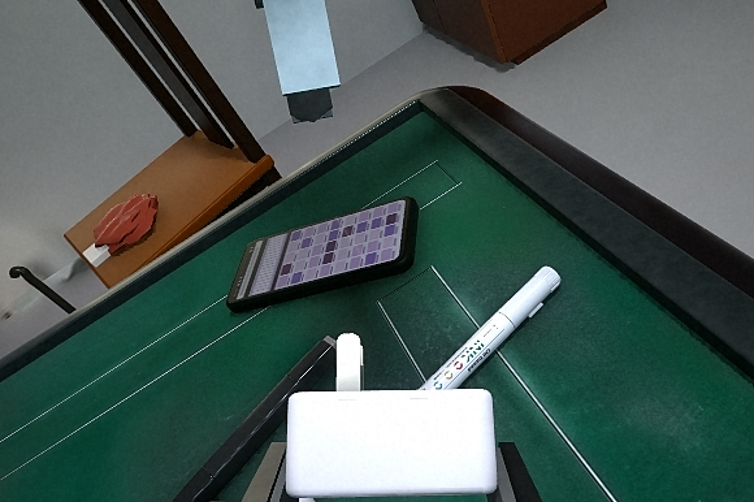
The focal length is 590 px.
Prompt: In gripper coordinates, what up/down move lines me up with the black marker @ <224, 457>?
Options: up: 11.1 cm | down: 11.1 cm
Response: down: 11.1 cm

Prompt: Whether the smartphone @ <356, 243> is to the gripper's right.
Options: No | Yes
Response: No

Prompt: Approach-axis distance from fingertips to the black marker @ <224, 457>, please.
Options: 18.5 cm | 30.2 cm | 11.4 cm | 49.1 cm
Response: 18.5 cm

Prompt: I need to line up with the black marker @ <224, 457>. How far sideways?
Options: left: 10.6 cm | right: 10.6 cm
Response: left: 10.6 cm

